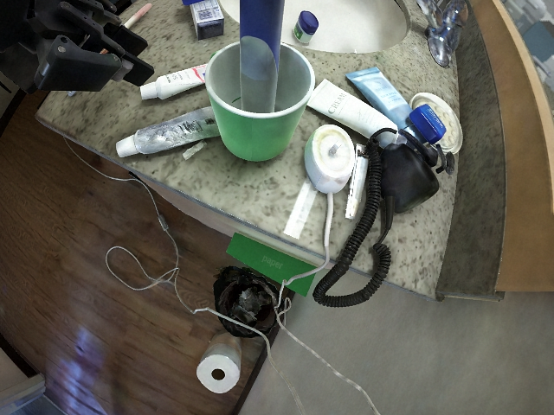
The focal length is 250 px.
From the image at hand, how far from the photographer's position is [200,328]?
0.951 meters

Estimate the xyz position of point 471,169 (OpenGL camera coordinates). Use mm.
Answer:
(230, 46, -232)

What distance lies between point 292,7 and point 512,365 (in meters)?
0.698

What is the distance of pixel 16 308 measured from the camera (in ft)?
2.629

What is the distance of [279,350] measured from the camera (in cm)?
75.8

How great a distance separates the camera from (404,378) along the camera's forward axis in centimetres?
21.4

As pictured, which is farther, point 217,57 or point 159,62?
point 159,62

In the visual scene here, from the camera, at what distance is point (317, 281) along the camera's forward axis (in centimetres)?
73.7

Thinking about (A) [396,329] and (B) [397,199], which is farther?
(A) [396,329]

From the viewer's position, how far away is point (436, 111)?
0.265m

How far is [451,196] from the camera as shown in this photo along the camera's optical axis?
9.80 inches

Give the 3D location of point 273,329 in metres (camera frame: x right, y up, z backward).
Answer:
(-0.013, -0.517, -0.972)

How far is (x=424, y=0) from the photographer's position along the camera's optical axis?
25.4cm

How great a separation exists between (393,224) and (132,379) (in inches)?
50.60

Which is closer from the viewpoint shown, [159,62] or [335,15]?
[159,62]

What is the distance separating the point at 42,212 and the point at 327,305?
1.518 m

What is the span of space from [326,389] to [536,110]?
50.0 cm
